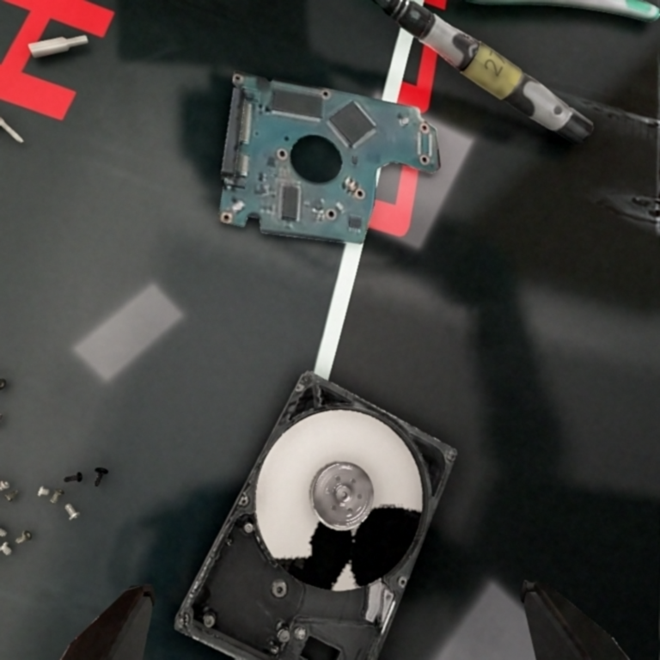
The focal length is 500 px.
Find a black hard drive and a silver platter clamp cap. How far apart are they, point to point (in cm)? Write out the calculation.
Black hard drive: at (259, 610), depth ≈ 17.7 cm
Silver platter clamp cap: at (347, 490), depth ≈ 18.7 cm
Gap across the image ≈ 5.0 cm
Depth gap = 18.7 - 17.7 = 1.0 cm
Straight-line distance = √(gap across the image² + depth gap²) = √(5.0² + 1.0²) = 5.1 cm
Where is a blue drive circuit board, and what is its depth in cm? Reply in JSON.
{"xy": [308, 204], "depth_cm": 21.8}
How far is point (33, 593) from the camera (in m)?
0.17
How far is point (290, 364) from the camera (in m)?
0.20
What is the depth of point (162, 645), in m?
0.17
